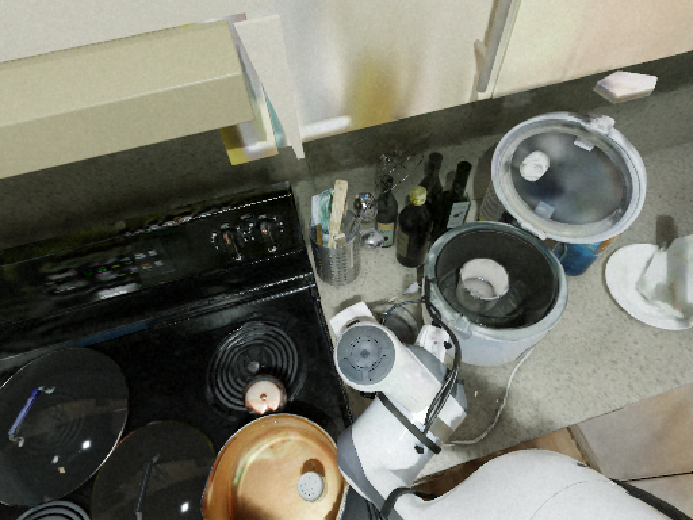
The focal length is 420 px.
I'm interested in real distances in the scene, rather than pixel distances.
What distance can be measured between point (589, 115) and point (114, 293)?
3.013ft

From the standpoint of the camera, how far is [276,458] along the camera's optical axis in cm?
82.0

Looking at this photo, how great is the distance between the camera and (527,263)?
912mm

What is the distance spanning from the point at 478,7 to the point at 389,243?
2.330ft

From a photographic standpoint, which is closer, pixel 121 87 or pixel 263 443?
pixel 121 87

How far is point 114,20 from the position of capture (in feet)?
1.11

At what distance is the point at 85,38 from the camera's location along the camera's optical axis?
0.34 meters

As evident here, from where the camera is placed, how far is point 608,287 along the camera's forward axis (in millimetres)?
1039

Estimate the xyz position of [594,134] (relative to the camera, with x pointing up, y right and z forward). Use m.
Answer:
(0.199, 0.394, 0.669)

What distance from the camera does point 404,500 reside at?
397 mm

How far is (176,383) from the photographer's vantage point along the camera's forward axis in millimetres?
926

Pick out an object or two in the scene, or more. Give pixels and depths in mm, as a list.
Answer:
- steel ladle (370, 240): 922 mm
- rice cooker (551, 178): 793 mm
- dark bottle (408, 230): 960 mm
- white dish (639, 256): 1053 mm
- dark lid (76, 392): 862 mm

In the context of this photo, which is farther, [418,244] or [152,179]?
[418,244]

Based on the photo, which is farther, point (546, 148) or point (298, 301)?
point (298, 301)

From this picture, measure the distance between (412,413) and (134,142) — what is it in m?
0.40

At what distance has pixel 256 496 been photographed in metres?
0.79

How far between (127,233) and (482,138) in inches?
30.98

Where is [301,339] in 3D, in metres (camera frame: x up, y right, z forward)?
(-0.182, -0.104, 0.967)
